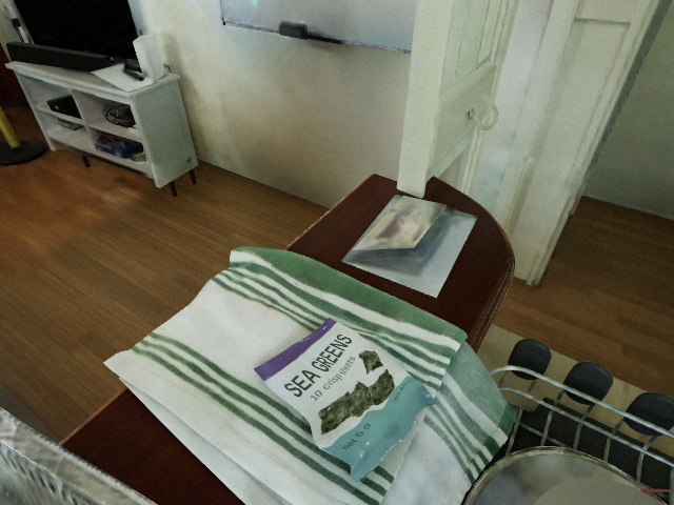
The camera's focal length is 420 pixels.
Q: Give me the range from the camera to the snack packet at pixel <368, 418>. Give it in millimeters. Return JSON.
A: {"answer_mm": 313}
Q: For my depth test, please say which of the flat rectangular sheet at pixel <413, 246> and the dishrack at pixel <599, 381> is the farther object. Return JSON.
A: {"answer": "flat rectangular sheet"}
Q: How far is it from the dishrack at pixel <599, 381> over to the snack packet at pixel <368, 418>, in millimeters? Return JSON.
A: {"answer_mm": 278}
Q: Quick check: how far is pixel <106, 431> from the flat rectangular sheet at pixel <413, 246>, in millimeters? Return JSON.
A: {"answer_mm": 391}
